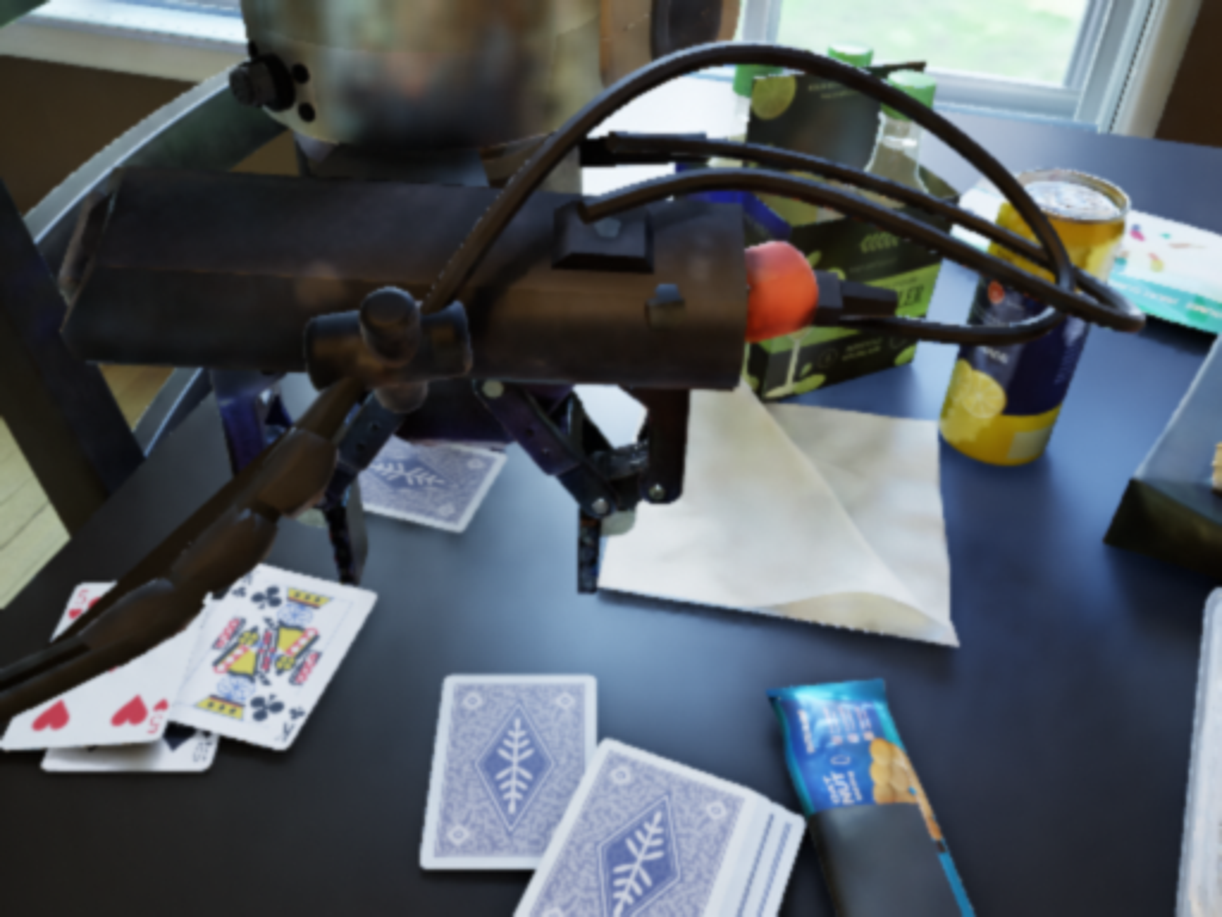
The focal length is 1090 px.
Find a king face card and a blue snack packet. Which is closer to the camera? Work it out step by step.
King face card: pixel (251, 657), depth ≈ 45.6 cm
Blue snack packet: pixel (881, 820), depth ≈ 39.6 cm
Compare the depths: 39.6 < 45.6
Answer: blue snack packet
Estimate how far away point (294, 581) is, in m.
0.491
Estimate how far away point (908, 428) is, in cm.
59.9
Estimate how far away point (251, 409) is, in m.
0.327
